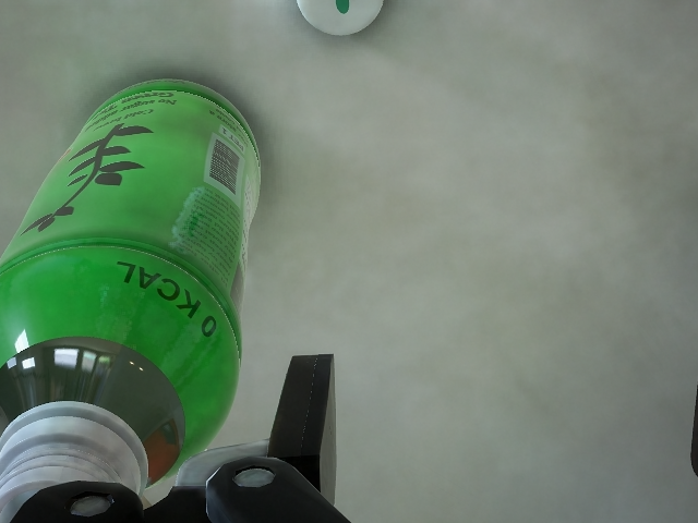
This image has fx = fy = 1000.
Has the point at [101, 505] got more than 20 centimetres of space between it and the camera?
no
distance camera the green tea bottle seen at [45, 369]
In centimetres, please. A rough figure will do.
around 22 centimetres
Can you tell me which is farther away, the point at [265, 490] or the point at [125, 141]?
the point at [125, 141]
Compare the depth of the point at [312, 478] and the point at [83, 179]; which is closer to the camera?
the point at [312, 478]
